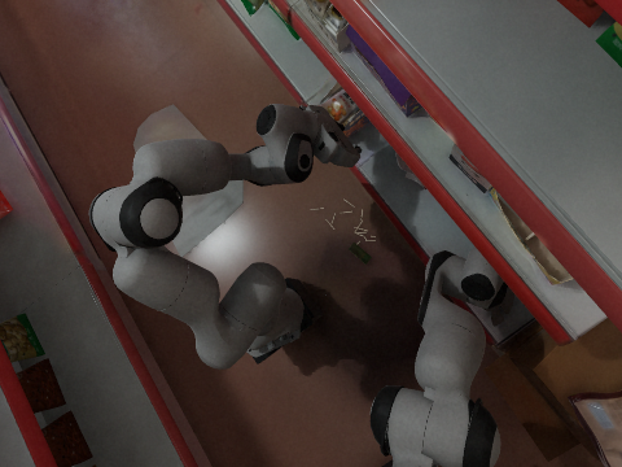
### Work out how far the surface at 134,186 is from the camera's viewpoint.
~767 mm

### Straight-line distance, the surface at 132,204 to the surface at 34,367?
~1022 mm

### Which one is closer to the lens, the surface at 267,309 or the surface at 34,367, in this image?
the surface at 267,309

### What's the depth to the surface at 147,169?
~794 mm

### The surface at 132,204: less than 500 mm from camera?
no

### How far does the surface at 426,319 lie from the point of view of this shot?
~916 mm

